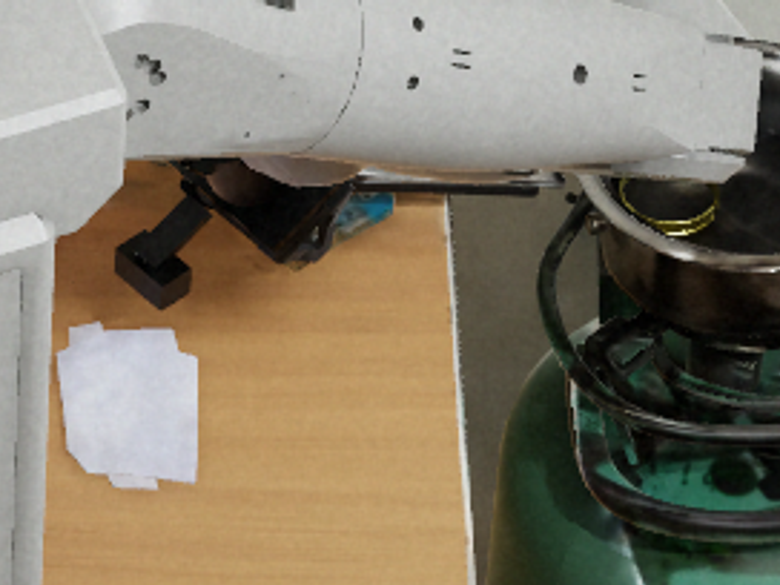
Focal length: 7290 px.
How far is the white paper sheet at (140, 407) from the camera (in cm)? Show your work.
Real size ~ 8.2 cm
Endpoints: (63, 407), (197, 407)
Apparent size = 197 - 63 = 134 px
Depth = focal length * real size / apparent size = 7290 * 8.2 / 134 = 446.1 cm
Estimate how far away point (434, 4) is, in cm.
372.7
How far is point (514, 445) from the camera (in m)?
4.679
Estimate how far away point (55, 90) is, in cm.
333.8
